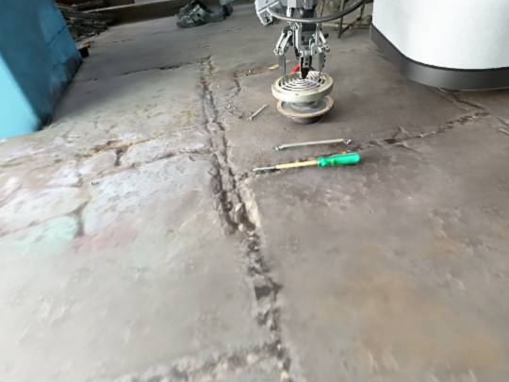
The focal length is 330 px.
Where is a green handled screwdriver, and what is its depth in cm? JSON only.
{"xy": [355, 157], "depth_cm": 65.2}
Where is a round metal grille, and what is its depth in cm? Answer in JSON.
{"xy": [290, 94], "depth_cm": 75.0}
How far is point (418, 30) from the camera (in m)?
0.746
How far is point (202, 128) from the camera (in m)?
0.852
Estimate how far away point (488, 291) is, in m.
0.431
